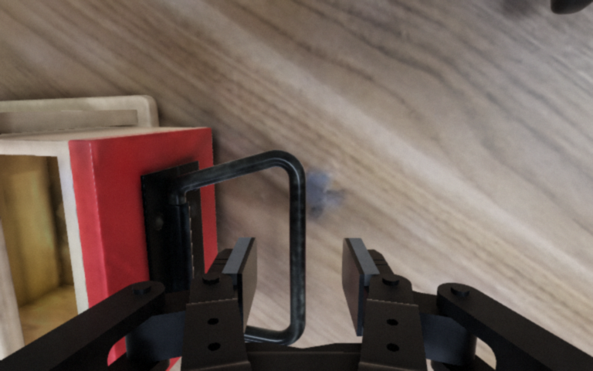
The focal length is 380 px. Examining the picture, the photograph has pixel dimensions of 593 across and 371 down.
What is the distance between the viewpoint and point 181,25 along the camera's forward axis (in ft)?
0.704

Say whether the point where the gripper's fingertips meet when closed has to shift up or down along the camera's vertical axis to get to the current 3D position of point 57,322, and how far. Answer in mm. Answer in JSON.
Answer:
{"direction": "down", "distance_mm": 45}

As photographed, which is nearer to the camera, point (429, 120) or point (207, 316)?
point (207, 316)

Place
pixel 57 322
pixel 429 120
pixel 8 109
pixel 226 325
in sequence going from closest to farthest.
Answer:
pixel 226 325 → pixel 429 120 → pixel 57 322 → pixel 8 109

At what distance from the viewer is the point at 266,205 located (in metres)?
0.223

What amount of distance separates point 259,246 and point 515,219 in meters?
0.140

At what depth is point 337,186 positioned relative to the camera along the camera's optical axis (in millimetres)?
210

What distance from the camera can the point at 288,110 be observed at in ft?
0.683

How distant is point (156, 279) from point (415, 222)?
0.434 ft

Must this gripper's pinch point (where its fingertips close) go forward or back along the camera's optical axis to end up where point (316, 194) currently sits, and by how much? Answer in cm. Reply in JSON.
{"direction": "forward", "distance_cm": 6.2}

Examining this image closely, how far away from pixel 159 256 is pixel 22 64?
18.3 cm

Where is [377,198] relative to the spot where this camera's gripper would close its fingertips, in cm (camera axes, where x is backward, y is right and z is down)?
(-5.3, 4.3, -2.5)

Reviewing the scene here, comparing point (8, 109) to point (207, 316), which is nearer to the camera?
point (207, 316)

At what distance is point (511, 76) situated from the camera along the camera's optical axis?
177 millimetres

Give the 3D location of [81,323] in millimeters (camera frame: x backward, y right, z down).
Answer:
(-90, -51, 33)

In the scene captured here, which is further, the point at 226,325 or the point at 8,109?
the point at 8,109

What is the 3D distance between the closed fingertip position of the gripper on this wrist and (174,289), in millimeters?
66

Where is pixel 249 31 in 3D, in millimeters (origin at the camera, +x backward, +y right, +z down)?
(-205, -26, -84)

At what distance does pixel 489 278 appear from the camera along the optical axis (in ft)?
0.650

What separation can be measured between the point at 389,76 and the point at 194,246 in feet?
0.437

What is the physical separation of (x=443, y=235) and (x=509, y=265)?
0.036 meters

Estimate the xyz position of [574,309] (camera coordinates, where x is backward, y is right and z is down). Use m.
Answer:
(-0.191, 0.140, 0.063)

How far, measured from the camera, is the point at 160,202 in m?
0.165

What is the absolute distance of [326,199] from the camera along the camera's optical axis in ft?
0.699

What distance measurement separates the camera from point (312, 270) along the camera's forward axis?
224 millimetres

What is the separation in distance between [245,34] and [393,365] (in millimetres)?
185

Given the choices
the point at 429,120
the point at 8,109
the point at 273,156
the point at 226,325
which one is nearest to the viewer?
the point at 226,325
